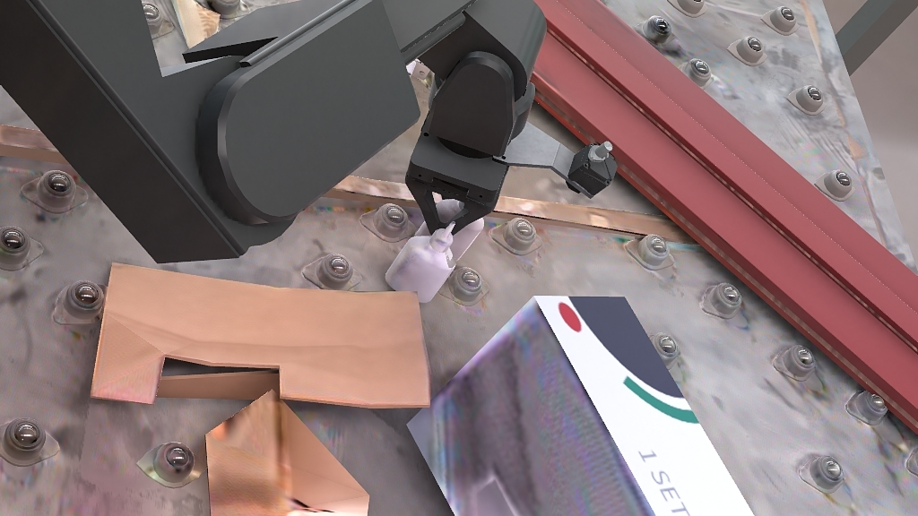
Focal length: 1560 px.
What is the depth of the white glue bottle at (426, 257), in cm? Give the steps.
Physical span ≈ 4.0 cm
Edges: (406, 243), (450, 273)
Apparent span = √((450 - 406)² + (273 - 243)²) = 53 px
Depth = focal length · physical span / apparent span = 1560 · 4.0 / 53 = 117.7 cm
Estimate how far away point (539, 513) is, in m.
1.00
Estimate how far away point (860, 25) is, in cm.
220.5
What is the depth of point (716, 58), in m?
1.49
